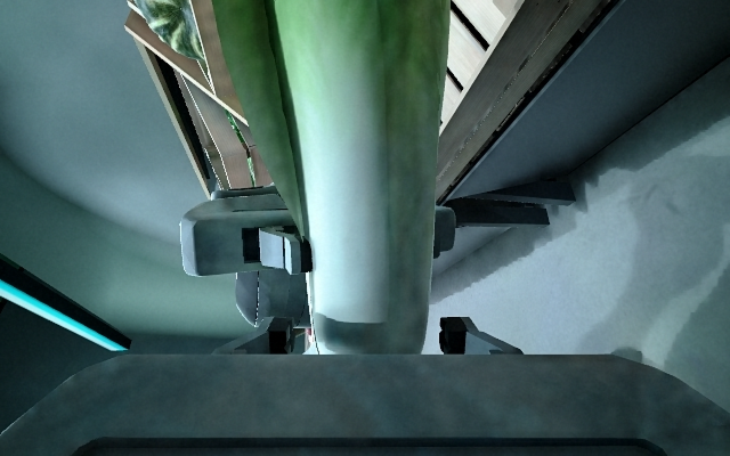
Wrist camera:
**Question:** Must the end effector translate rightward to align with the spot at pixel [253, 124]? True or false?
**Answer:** false

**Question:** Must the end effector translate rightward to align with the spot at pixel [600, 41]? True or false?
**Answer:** true

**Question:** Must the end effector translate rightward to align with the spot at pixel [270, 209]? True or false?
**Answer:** false

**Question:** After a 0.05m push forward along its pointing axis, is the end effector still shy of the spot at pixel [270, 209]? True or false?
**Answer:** true

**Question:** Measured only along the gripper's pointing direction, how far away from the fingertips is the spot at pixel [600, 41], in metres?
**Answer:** approximately 0.253m

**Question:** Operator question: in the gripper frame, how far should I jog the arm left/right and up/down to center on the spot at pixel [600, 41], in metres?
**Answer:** 0.273m right and 0.224m up

